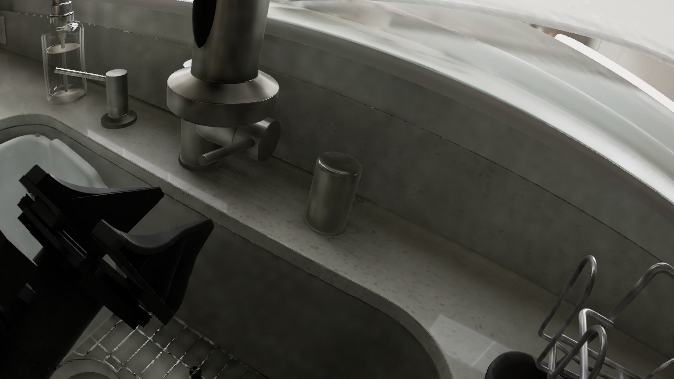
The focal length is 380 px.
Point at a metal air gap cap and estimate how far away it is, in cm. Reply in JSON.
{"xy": [337, 179], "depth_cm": 33.0}
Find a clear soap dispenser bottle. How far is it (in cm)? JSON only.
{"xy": [59, 47], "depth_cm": 39.4}
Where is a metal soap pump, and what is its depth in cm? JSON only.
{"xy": [115, 81], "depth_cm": 39.6}
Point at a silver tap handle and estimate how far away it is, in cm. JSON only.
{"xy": [254, 139], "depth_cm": 34.7}
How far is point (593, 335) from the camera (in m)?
0.197
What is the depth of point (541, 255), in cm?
36.9
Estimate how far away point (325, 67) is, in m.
0.366
